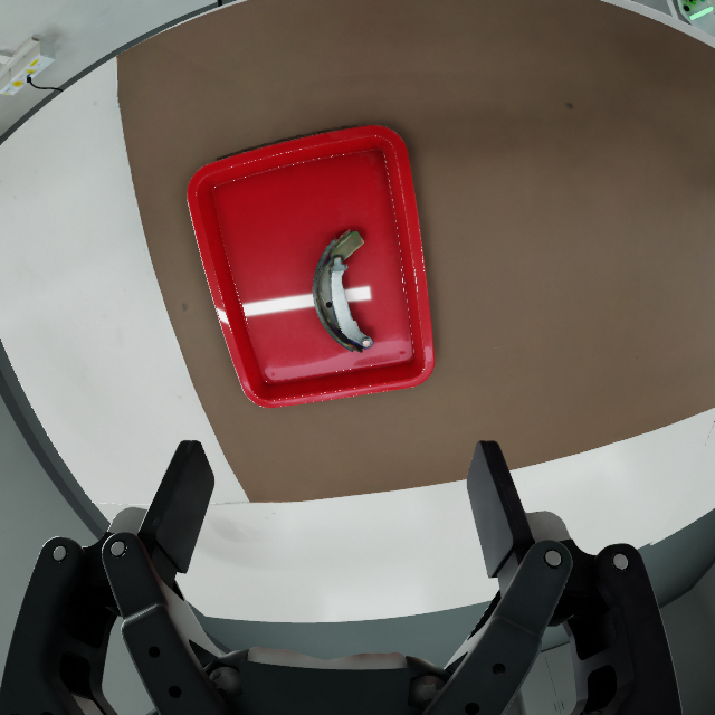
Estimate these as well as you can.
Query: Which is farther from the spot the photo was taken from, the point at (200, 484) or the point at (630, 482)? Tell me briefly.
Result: The more distant is the point at (630, 482).
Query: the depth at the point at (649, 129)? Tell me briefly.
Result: Somewhere near 0.326 m.
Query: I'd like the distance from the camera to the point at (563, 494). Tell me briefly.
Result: I'd say 0.630 m.
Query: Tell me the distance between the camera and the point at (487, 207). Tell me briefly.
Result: Close to 0.400 m.
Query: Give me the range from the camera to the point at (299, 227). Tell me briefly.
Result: Around 0.410 m.
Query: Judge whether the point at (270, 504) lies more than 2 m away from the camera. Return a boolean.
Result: False
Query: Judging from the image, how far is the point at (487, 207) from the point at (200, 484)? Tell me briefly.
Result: approx 0.435 m
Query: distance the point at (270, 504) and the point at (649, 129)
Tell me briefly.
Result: Best guess: 0.925 m.
